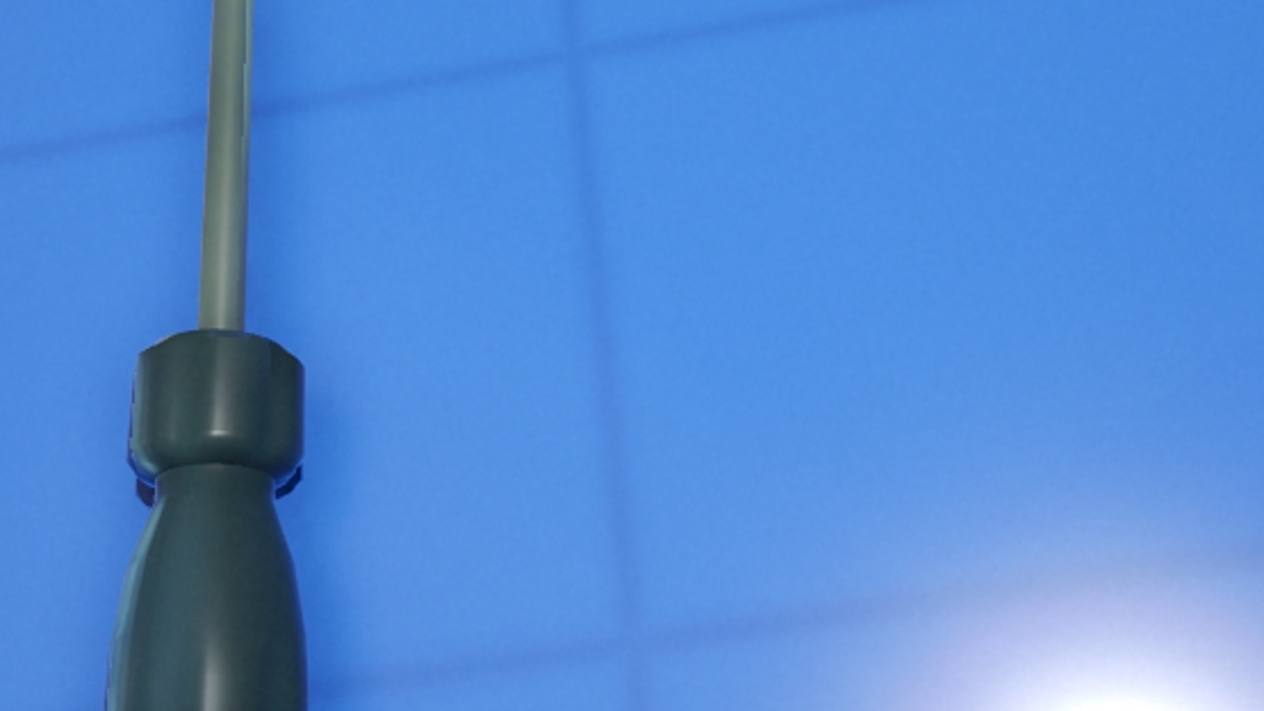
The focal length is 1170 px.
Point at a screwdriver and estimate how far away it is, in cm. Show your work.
Position in the image: (197, 577)
Opposite edges: (128, 435), (305, 435)
Size in pixels = 305 - 128 = 177 px
Physical size ≈ 2.1 cm
Distance from the camera = focal length · physical size / size in pixels = 1170 · 2.1 / 177 = 13.9 cm
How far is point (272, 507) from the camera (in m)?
0.144
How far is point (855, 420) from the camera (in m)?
0.151
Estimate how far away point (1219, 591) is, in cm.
13.8
